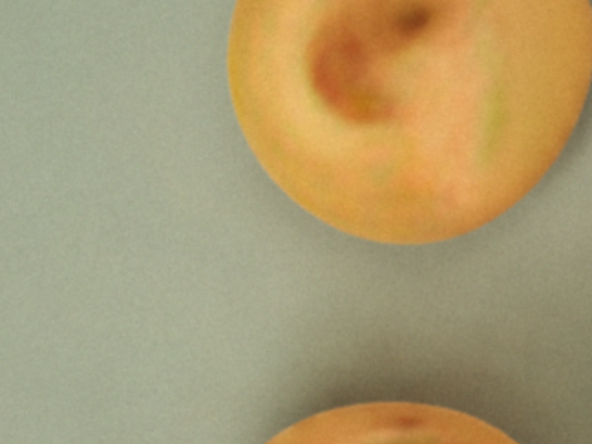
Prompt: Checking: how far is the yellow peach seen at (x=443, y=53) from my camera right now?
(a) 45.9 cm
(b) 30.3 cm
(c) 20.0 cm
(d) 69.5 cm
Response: c

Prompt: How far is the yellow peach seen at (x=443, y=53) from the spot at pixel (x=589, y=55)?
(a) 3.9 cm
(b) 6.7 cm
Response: a

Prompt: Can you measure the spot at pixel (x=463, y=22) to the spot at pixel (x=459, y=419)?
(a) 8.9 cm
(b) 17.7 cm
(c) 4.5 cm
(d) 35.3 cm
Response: a

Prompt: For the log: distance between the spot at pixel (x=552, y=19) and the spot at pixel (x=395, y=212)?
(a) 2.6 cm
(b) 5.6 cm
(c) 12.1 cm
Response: b

